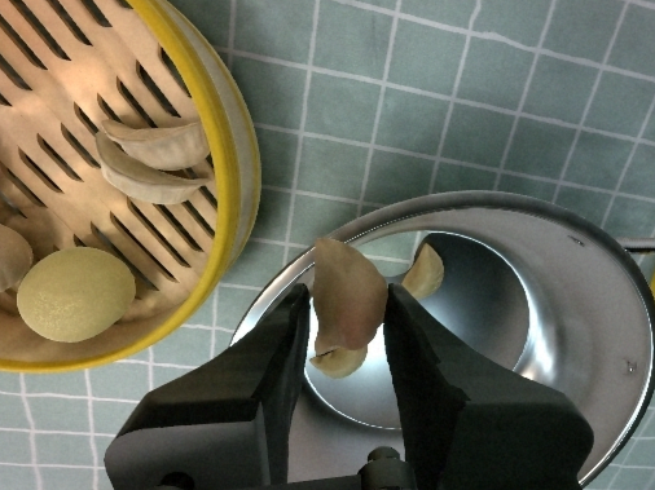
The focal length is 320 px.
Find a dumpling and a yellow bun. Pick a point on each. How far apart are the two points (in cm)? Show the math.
Dumpling: at (342, 286), depth ~ 10.4 cm
Yellow bun: at (65, 290), depth ~ 16.3 cm
Gap in the image plane ~ 14.5 cm
Depth gap = 16.3 - 10.4 = 5.9 cm
Straight-line distance = sqrt(gap in the image plane**2 + depth gap**2) = sqrt(14.5**2 + 5.9**2) = 15.7 cm
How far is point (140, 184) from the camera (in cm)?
15.9
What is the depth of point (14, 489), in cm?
28.2
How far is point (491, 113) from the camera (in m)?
0.214
